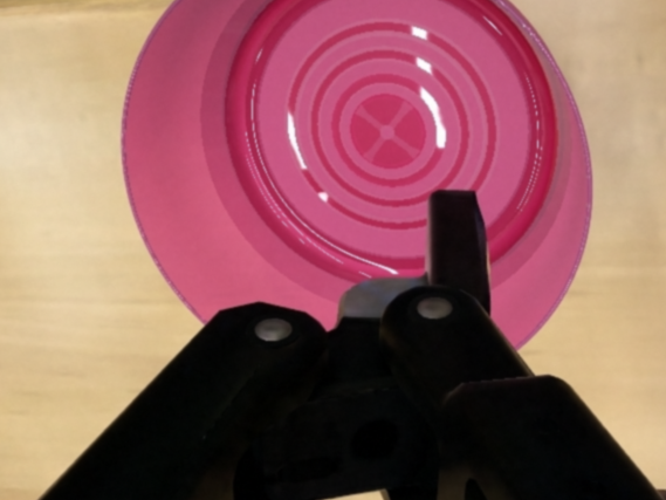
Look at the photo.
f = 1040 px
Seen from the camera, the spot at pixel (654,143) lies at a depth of 0.273 m.
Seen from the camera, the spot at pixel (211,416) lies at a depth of 0.101 m.
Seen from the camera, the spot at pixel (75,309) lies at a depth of 0.355 m.
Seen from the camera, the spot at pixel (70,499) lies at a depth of 0.088 m.
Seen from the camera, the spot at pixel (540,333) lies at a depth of 0.306 m.
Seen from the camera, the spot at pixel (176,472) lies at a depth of 0.092 m.
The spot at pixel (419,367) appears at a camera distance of 0.109 m.
